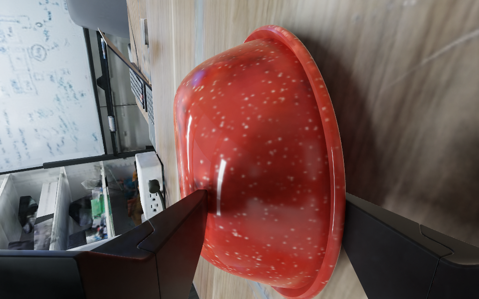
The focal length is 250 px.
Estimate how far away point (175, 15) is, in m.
0.330
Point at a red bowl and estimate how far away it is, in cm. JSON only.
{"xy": [290, 236], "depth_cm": 10.2}
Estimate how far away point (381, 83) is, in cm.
10.9
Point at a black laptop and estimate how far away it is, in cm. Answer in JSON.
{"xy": [151, 110], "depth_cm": 84.3}
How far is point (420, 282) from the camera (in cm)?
6.1
